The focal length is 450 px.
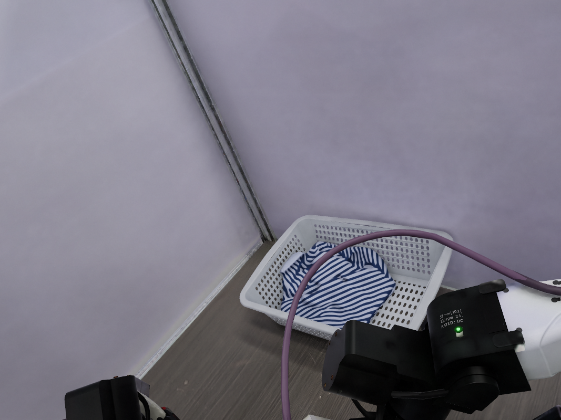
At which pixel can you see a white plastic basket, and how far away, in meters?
[252, 301], 0.882 meters

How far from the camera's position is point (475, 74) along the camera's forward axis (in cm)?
60.7

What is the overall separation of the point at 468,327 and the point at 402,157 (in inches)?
18.14

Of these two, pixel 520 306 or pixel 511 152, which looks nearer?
pixel 520 306

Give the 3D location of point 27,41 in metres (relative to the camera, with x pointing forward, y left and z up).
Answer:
(0.723, 0.405, 0.271)

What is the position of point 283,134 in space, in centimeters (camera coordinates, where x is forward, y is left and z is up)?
(91.9, -0.5, 15.4)

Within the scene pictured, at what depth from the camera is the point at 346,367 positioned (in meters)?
0.39

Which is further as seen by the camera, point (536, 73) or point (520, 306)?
point (536, 73)

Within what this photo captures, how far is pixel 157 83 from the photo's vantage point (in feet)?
2.98

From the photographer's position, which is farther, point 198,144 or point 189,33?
point 198,144

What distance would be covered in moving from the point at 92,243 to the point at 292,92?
18.56 inches

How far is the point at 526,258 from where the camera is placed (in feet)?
2.48

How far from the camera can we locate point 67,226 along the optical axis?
81.7 cm

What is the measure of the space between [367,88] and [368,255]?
0.35m

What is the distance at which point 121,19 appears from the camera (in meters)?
0.83

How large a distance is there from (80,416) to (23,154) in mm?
498

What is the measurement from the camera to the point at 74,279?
84.2 cm

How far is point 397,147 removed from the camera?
30.15 inches
